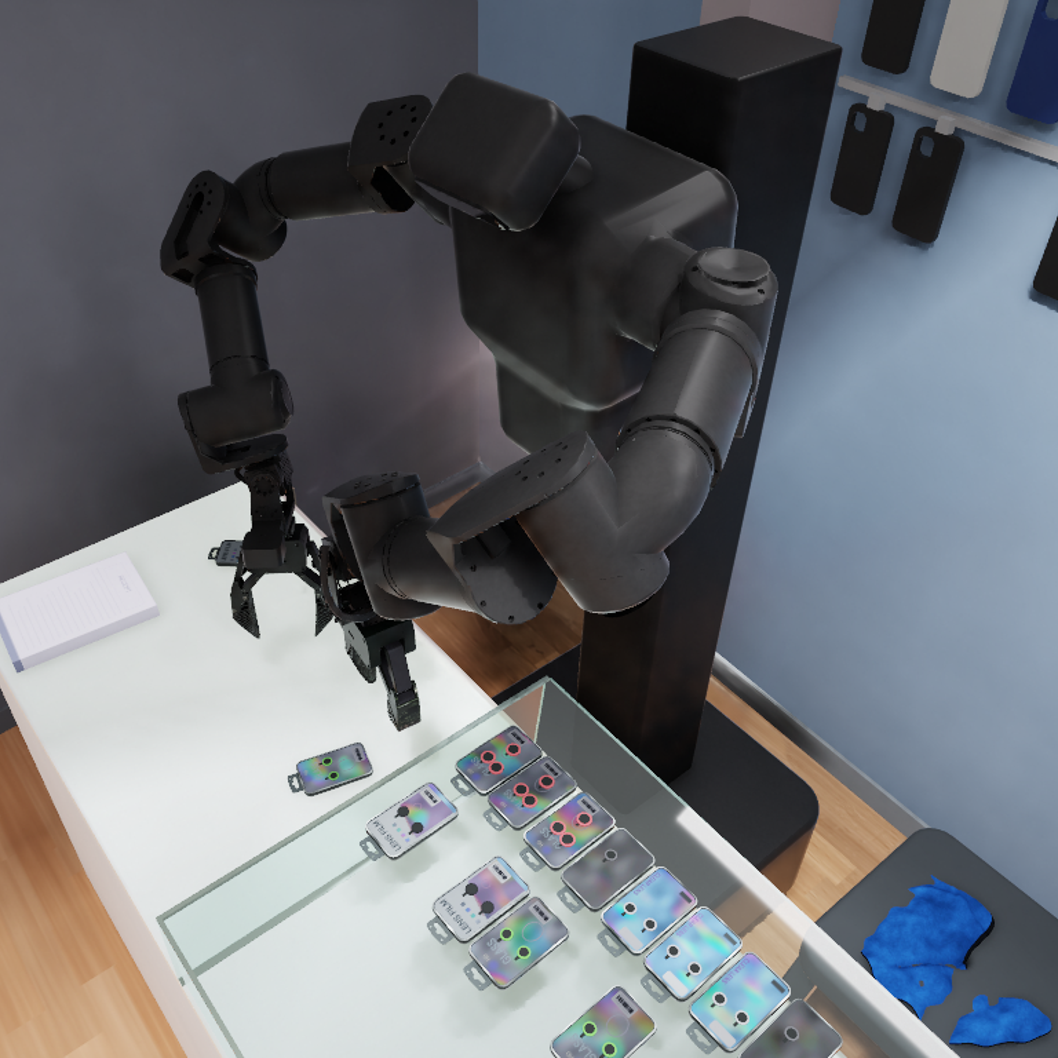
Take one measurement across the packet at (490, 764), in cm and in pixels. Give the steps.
Physical size: about 10.7 cm
Endpoints: (456, 789), (530, 737)
Size in the image = sqrt((530 - 456)^2 + (789 - 737)^2) = 90 px
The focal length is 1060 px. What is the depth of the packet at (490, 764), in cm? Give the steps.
Distance = focal length * physical size / size in the image = 1060 * 10.7 / 90 = 126.0 cm
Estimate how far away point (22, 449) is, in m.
2.081
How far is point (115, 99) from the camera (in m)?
1.857
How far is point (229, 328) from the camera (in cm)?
132.1
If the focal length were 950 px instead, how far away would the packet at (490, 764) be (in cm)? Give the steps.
Distance = focal length * physical size / size in the image = 950 * 10.7 / 90 = 112.9 cm
